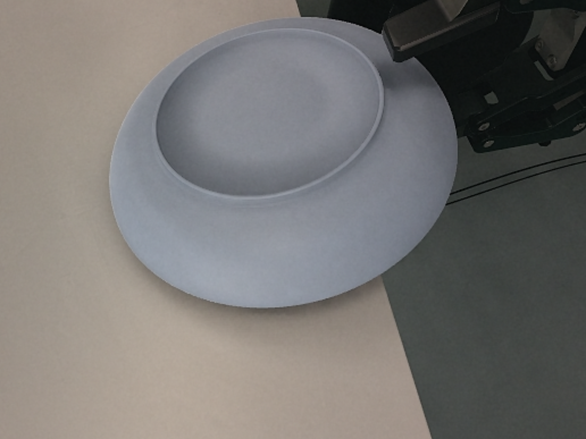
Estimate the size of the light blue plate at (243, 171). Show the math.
True span: about 17.3 cm
Edges: (115, 218), (449, 107)
Span in pixels = sqrt((449 - 115)^2 + (218 - 107)^2) = 352 px
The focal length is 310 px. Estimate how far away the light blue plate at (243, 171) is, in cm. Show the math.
Depth = focal length * true span / span in pixels = 310 * 17.3 / 352 = 15.2 cm
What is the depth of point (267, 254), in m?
0.133
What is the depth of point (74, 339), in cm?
15.6
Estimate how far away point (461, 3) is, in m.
0.118
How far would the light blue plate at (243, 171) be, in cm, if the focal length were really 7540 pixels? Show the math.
Depth = focal length * true span / span in pixels = 7540 * 17.3 / 352 = 370.6 cm
